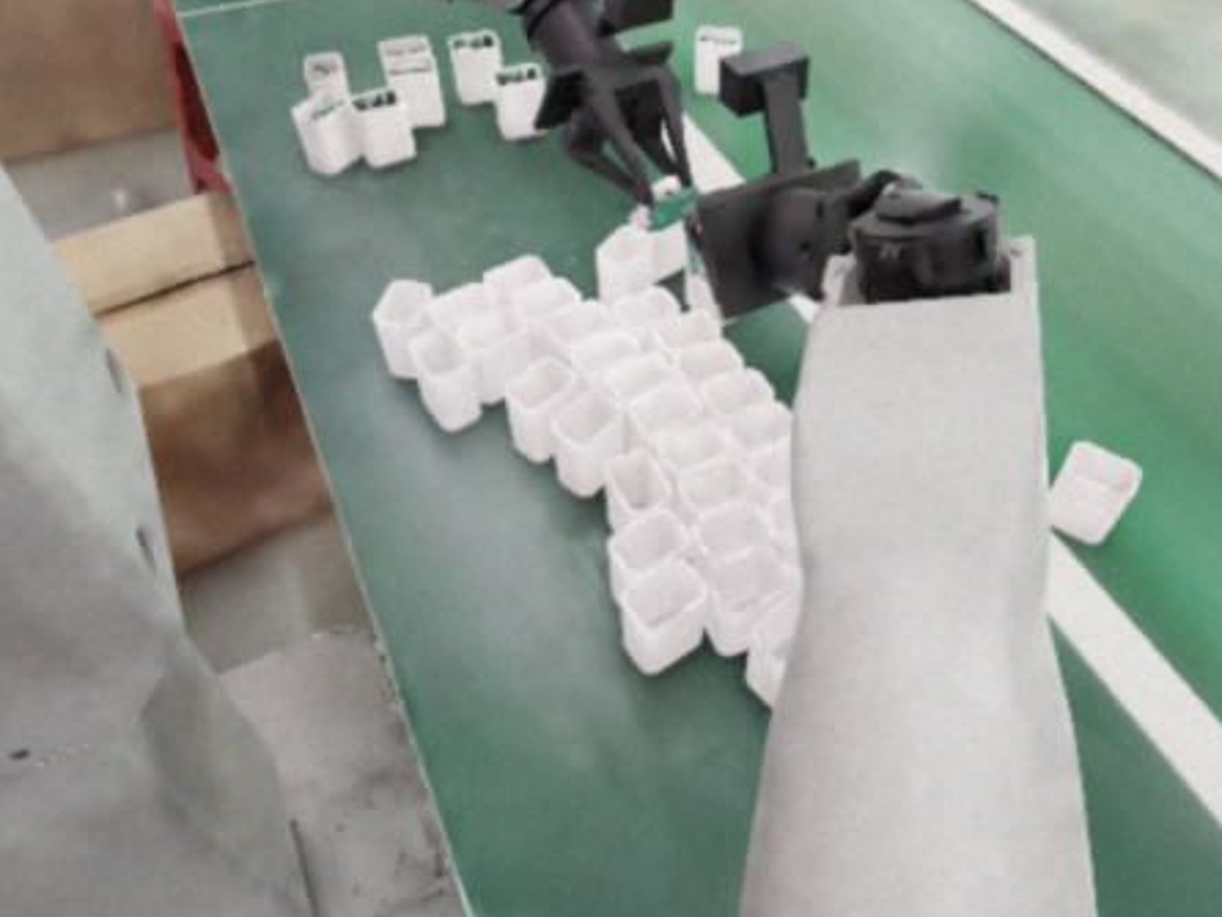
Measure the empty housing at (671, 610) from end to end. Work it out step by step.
Actual size: about 5.6 cm
Endpoints: (623, 642), (705, 588)
Size in the image = sqrt((705 - 623)^2 + (642 - 588)^2) = 98 px
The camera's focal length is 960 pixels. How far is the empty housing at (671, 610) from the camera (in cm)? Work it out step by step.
Distance from the camera = focal length * actual size / size in the image = 960 * 5.6 / 98 = 54.9 cm
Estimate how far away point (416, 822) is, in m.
0.951
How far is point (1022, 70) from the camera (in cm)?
99.2
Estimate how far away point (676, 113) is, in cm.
69.5
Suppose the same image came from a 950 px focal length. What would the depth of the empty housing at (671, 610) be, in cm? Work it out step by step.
Distance from the camera = focal length * actual size / size in the image = 950 * 5.6 / 98 = 54.3 cm
